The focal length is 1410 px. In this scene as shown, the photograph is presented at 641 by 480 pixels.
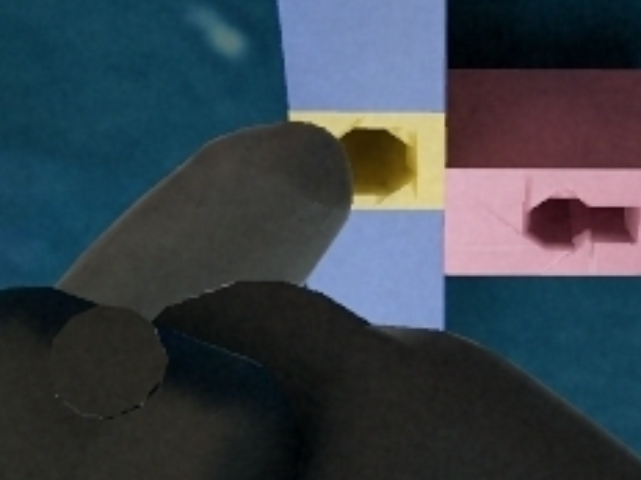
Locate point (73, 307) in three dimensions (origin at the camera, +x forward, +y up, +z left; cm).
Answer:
(6.0, -0.3, 1.0)

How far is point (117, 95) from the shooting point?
0.22 meters

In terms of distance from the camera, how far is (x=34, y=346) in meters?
0.06

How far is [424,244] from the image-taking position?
197 millimetres

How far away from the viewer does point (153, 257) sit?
0.12 metres

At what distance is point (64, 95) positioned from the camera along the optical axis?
0.22 metres

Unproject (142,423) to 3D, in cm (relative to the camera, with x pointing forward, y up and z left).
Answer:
(5.6, -0.7, 0.7)

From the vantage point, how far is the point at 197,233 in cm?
12.4

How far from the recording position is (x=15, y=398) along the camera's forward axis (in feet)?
0.19

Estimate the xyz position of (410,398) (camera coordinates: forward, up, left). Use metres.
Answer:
(0.058, -0.006, -0.004)

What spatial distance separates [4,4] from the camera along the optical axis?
0.670 feet

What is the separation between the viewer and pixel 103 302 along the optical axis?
0.400ft
